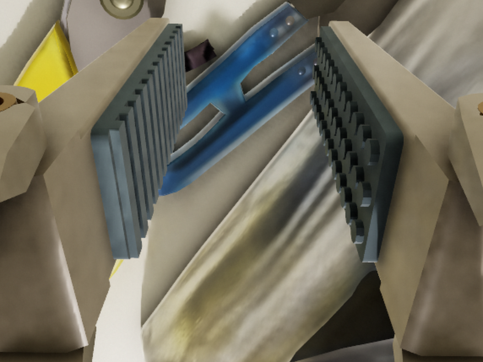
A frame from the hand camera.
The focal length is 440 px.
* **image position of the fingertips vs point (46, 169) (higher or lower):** higher
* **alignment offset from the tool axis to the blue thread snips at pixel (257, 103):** right: 0.2 centimeters, down: 1.8 centimeters
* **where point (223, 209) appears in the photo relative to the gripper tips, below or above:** below
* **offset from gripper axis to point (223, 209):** left: 0.9 centimeters, down: 5.6 centimeters
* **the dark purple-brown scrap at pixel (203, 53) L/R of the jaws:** left
